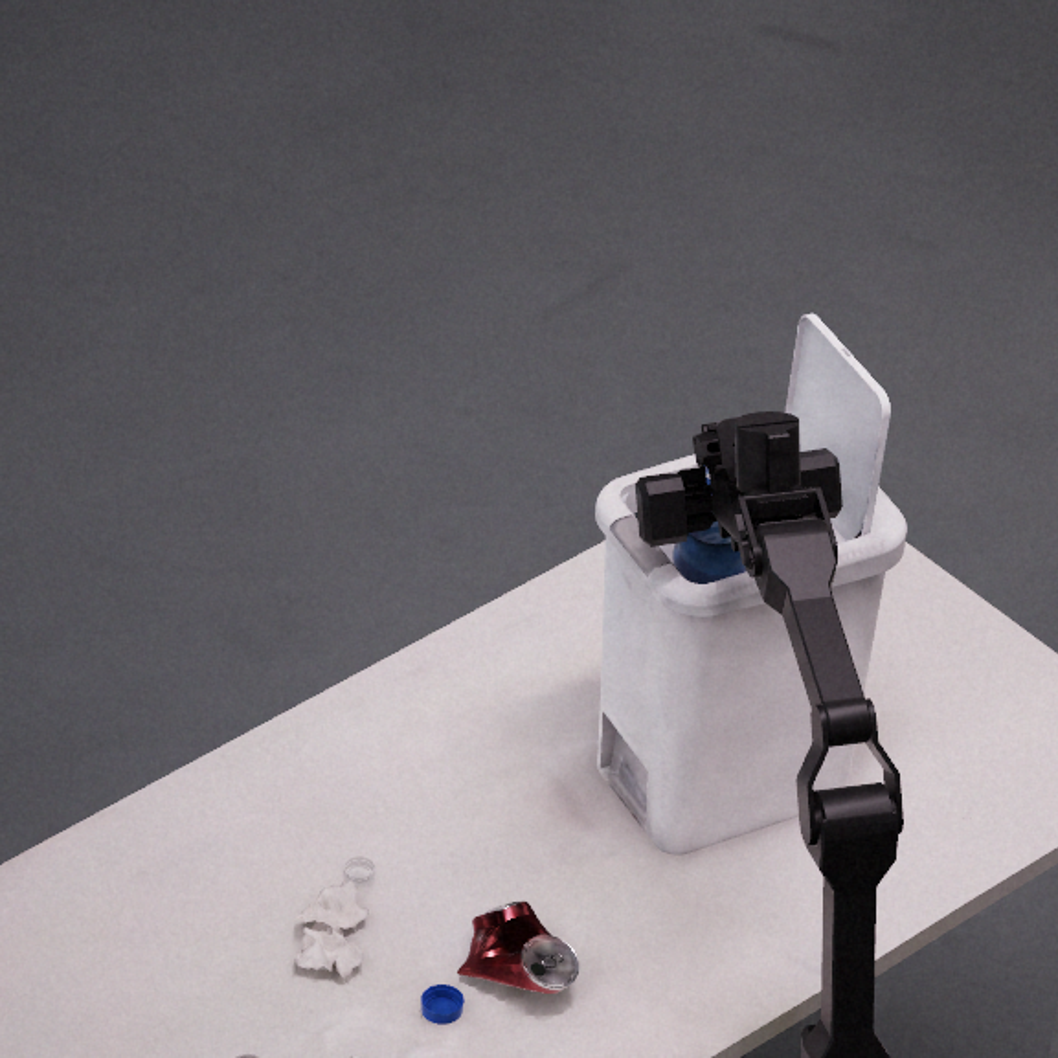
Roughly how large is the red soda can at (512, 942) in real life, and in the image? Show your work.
True size ≈ 10.3 cm
Opposite edges: (474, 934), (578, 957)
Size in pixels = √((578 − 474)² + (957 − 934)²) = 107 px
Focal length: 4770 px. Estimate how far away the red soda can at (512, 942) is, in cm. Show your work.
Distance from the camera = focal length × true size / size in pixels = 4770 × 10.3 / 107 = 459.2 cm
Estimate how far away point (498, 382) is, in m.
6.335
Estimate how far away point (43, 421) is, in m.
6.202
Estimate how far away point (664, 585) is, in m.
4.354
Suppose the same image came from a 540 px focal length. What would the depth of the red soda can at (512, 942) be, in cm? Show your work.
Distance from the camera = focal length × true size / size in pixels = 540 × 10.3 / 107 = 52.0 cm
